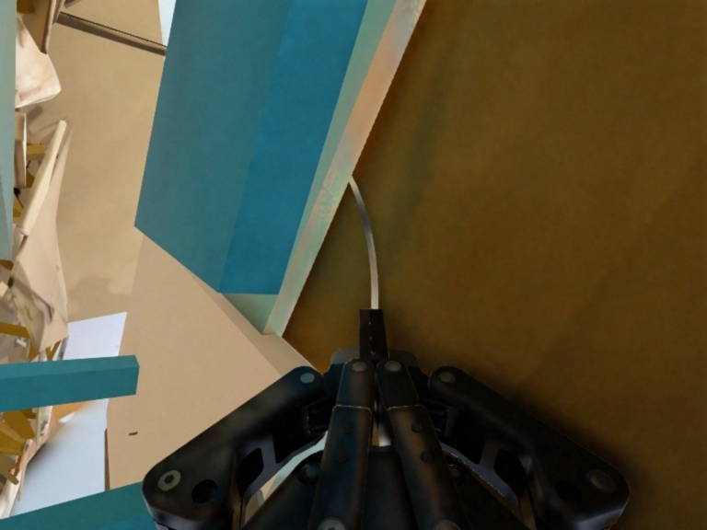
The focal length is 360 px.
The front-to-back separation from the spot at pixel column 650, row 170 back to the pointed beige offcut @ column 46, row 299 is 977 millimeters.
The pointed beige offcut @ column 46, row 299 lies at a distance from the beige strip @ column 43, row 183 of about 357 millimeters.
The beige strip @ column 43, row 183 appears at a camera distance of 965 millimeters.
